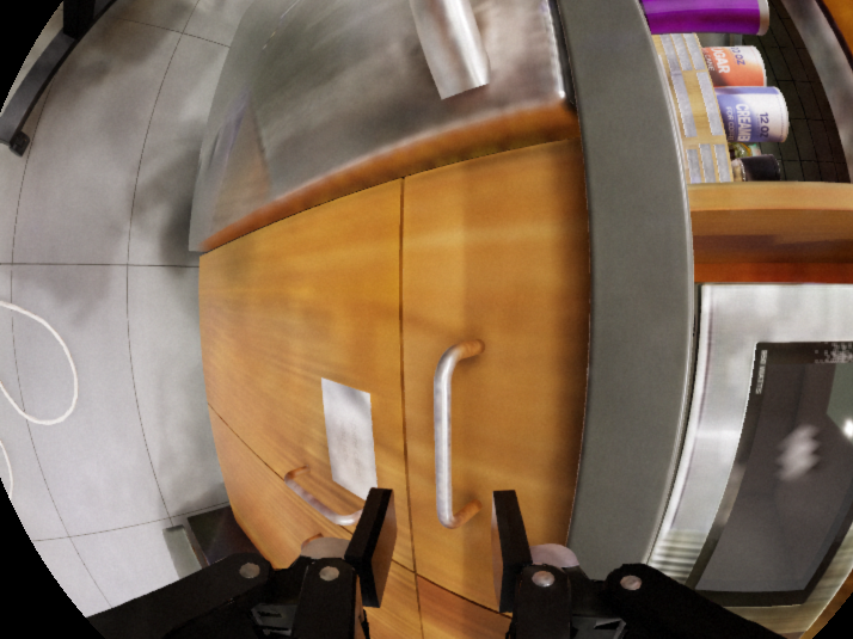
### How far laterally do the gripper fingers have to travel to be aligned with the purple tumbler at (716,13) (centimeters)?
right: 26.3

### How far laterally do the gripper fingers have to travel to be aligned with point (425,71) (centimeters)?
left: 1.3

### How far laterally do the gripper fingers have to travel to be aligned with point (568,126) (centimeters)?
right: 5.8

### How far laterally do the gripper fingers have to travel to be aligned with point (557,319) (centimeters)?
right: 5.0

### Gripper vs the purple tumbler in the camera picture: move up or move down to point straight at it?
up

### Given the gripper's current pointing direction, how far ahead of the fingertips is the purple tumbler (centimeters)? Leave out the unit.
8.9

